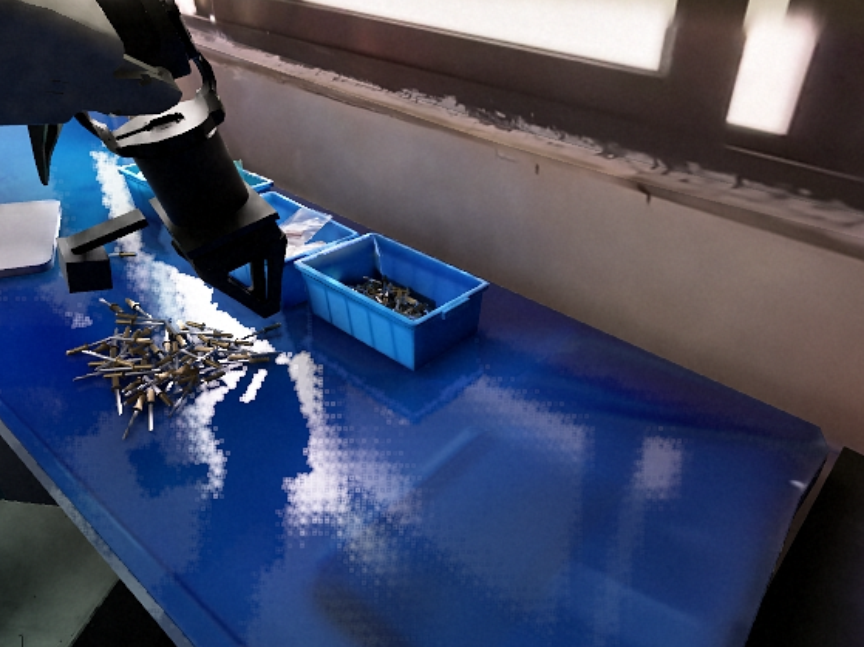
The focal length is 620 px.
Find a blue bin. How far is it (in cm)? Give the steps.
Position in the image: (357, 311)
Edges: (301, 259), (471, 335)
Size in the image = √((471 - 301)² + (335 - 259)²) = 186 px
Real size ≈ 16.5 cm
Depth = focal length × real size / size in the image = 620 × 16.5 / 186 = 55.0 cm
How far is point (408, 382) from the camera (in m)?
0.497
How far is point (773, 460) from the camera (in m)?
0.456
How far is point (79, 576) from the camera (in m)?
0.854
